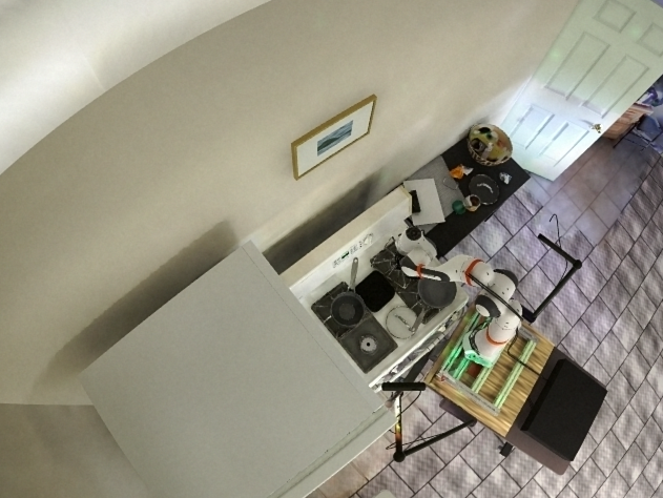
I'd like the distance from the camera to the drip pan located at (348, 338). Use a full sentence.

The drip pan located at (348, 338) has a depth from the camera of 2.06m.

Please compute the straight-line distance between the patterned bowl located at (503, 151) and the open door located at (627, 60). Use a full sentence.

The Euclidean distance from the patterned bowl located at (503, 151) to the open door located at (627, 60) measures 1.07m.

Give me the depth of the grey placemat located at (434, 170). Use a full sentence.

The distance between the lens and the grey placemat located at (434, 170) is 2.57m.

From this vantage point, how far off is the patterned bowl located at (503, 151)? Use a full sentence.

The z-distance from the camera to the patterned bowl located at (503, 151) is 2.54m.

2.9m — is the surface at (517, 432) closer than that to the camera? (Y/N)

Y

